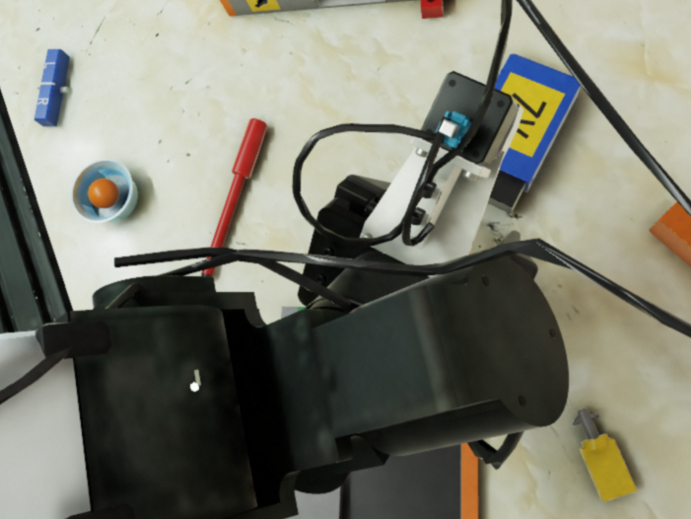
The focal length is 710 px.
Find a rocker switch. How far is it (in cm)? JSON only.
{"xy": [53, 86], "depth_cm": 54.7}
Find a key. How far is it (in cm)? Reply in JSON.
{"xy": [593, 450], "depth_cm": 41.1}
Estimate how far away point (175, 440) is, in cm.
21.0
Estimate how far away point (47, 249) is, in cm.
52.8
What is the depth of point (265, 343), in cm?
24.9
